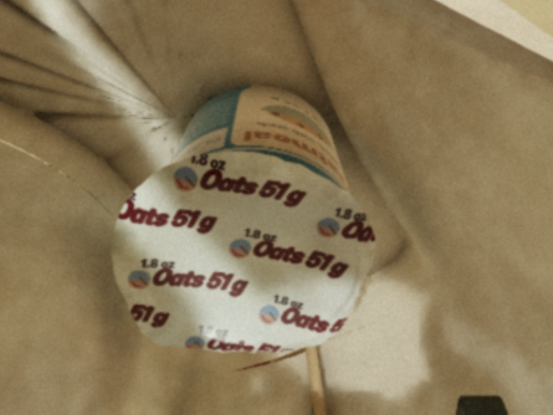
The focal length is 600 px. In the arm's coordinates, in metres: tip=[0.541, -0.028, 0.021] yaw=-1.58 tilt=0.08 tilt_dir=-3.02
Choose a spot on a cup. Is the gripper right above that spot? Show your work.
Cup: pixel (237, 187)
Spot straight below the gripper: (252, 155)
Gap right in the image ≈ -0.006 m
Gap up in the image ≈ -0.013 m
Image right, in the arm's axes = (cos(yaw), sin(yaw)) = (cos(-1.58), sin(-1.58)) = (-0.009, -1.000)
Image up, in the arm's axes = (-sin(yaw), cos(yaw)) = (1.000, -0.009)
Move = gap right × image right + gap up × image up = -0.006 × (-0.009, -1.000) + (-0.013) × (1.000, -0.009) = (-0.013, 0.006) m
New position = tip + move = (0.541, -0.028) + (-0.013, 0.006) = (0.528, -0.022) m
Length of the move = √((-0.013)² + 0.006²) = 0.014 m
Lined up (within 0.02 m)? 0.014 < 0.02, so yes
